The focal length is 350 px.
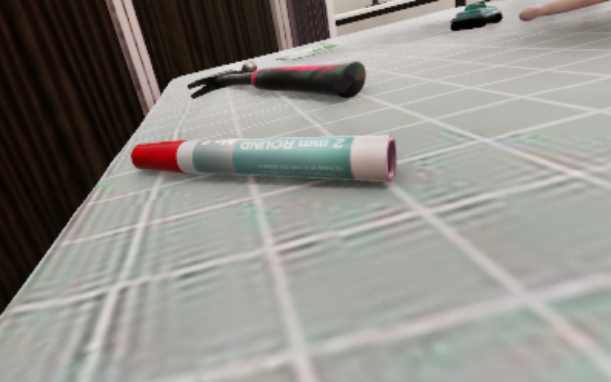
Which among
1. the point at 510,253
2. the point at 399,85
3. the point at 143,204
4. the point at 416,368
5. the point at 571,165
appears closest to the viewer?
the point at 416,368

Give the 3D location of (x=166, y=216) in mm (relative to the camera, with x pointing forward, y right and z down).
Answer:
(136, -59, 10)

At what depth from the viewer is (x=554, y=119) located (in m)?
0.165

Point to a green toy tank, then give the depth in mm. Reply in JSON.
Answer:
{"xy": [479, 13], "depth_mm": 459}

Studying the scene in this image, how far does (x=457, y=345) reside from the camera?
0.239 ft

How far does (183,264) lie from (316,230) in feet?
0.139

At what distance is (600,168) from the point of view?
12.4cm

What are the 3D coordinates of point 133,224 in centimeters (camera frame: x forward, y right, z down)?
(13.4, -7.3, 1.4)

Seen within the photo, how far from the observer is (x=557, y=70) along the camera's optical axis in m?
0.235

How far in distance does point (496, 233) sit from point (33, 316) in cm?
12.9

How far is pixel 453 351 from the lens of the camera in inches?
2.83

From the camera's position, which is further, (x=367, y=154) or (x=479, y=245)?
(x=367, y=154)

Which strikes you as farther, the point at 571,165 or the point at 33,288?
the point at 571,165

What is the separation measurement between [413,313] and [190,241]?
7.3 cm

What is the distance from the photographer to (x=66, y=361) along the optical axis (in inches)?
2.96

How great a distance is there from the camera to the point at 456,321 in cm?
7.8

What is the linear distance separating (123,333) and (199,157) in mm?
96

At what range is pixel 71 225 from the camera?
0.462ft
